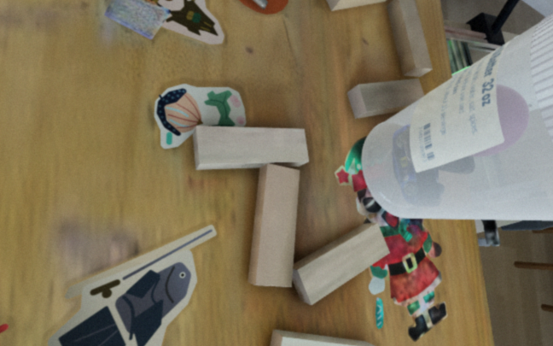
(1) Is point (x=381, y=275) more in the foreground than the wooden block at (x=221, y=155)?
a: No
b: Yes
Solution: a
(2) Which is further into the scene, point (x=340, y=34) or point (x=301, y=225)?
a: point (x=340, y=34)
b: point (x=301, y=225)
Solution: a
(3) I'm trying to figure out how much farther back point (x=346, y=274) is than point (x=18, y=225). Any idea?
a: 0.352 m
b: 0.103 m
c: 0.190 m
d: 0.056 m
Solution: d
(4) Which lies at the greater depth: point (x=276, y=263) or point (x=312, y=229)?
a: point (x=312, y=229)
b: point (x=276, y=263)
Solution: a
(5) Can you estimate how far point (x=312, y=229) is from the wooden block at (x=221, y=155)?
a: 0.191 m
b: 0.086 m
c: 0.058 m
d: 0.128 m
Solution: b
